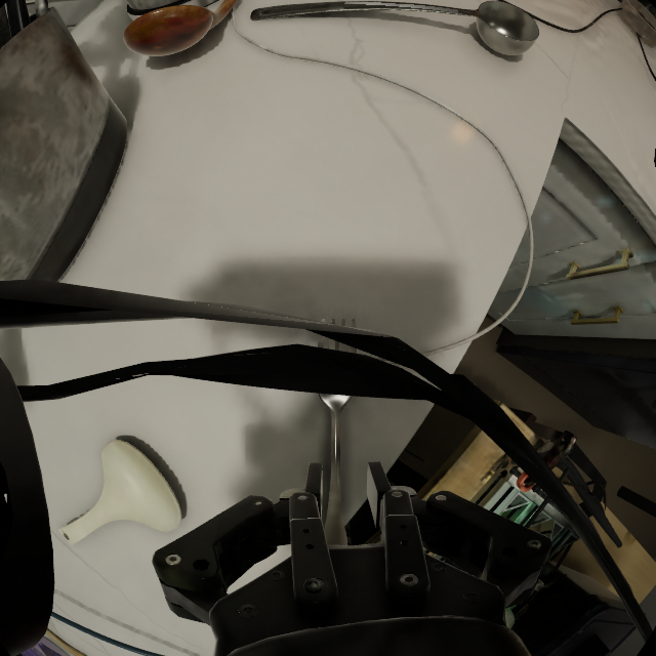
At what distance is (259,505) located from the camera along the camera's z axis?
113mm

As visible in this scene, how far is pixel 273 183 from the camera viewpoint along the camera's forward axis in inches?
7.88

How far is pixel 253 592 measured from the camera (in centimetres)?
6.5

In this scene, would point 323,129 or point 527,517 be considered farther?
point 527,517

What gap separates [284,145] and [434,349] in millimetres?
178

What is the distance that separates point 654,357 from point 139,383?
0.83m

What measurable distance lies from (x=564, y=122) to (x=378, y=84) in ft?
0.67

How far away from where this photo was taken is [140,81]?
19.8 centimetres

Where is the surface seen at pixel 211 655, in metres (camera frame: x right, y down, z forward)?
(-0.132, 0.371, 0.199)

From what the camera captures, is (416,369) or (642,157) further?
(642,157)

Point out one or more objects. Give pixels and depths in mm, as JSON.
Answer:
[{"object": "metal fork", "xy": [335, 528], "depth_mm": 196}, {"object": "metal scoop", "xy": [504, 24], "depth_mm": 186}, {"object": "reddish-brown wooden spoon", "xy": [196, 23], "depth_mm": 153}, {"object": "cream plastic spoon", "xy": [136, 501], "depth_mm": 195}]

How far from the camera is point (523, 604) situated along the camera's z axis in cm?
31.9

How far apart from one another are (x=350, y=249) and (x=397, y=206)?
46 millimetres

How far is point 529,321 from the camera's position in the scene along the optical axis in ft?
2.66

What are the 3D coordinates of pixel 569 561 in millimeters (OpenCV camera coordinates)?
(504, 487, 389)

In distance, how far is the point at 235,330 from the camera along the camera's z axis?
0.656ft

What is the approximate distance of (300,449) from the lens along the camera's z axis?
0.20 m
